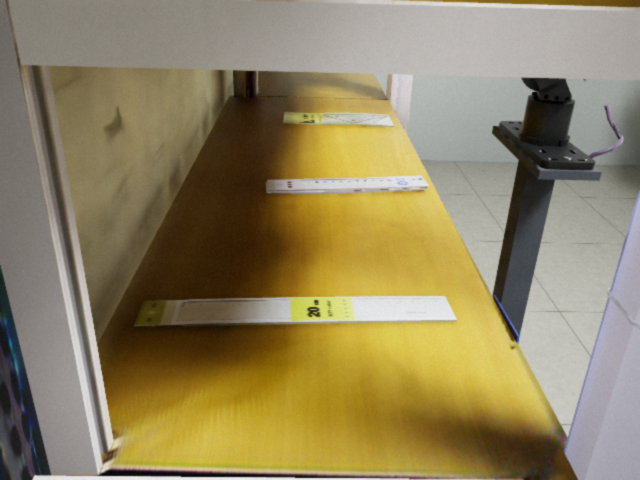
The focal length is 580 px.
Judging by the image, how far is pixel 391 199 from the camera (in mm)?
679

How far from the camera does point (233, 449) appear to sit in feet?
1.085

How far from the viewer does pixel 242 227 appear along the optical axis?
0.597 metres

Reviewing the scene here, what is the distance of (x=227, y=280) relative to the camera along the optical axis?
500 mm

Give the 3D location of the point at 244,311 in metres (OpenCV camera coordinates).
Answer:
(-0.059, 0.056, 0.452)

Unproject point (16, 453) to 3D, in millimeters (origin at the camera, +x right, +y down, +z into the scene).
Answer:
(-142, 100, 270)

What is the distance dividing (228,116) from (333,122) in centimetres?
18.4

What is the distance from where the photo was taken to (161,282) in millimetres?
494

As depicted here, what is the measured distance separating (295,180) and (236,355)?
1.119 ft

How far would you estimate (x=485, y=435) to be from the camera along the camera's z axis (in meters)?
0.347

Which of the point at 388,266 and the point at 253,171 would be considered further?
the point at 253,171

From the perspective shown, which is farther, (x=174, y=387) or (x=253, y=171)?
(x=253, y=171)

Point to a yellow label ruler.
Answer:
(270, 309)

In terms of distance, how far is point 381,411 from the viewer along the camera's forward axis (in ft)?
1.188

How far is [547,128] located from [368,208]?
31.1 centimetres

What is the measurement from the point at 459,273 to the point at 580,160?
0.334m

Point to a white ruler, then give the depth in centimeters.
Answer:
(416,180), 71.5 centimeters

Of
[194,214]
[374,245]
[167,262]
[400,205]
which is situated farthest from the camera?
[400,205]

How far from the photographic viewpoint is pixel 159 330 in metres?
0.432
